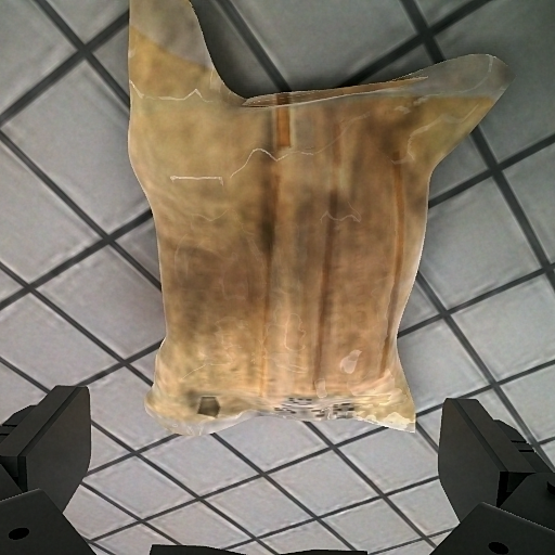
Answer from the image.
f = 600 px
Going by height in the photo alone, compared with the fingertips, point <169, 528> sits lower.
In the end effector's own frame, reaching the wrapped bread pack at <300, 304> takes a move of 1.0 cm to the right, 2.4 cm up and 2.3 cm forward.
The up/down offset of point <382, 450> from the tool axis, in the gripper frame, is 6.6 cm down.
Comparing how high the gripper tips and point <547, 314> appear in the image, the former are lower.
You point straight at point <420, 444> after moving 6.7 cm to the right and 6.2 cm down.
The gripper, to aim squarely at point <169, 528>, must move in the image down.
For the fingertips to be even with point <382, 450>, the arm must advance 10.9 cm.
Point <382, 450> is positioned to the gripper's right.
